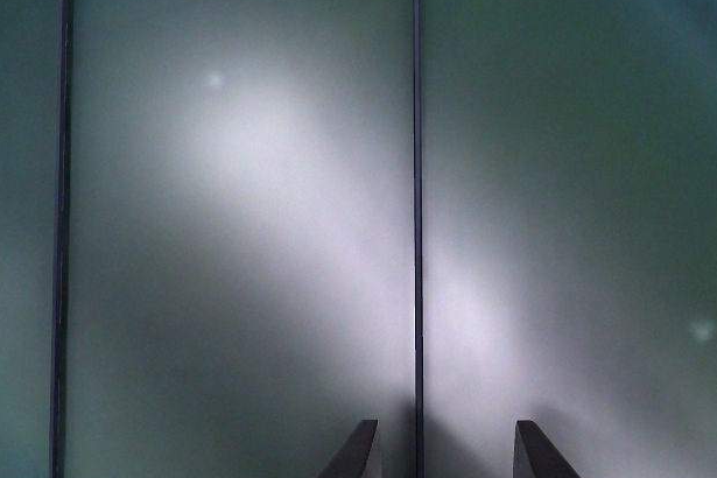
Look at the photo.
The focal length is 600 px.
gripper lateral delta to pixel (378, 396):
0.014 metres left.
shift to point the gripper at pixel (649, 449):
0.040 metres right and 0.011 metres down.
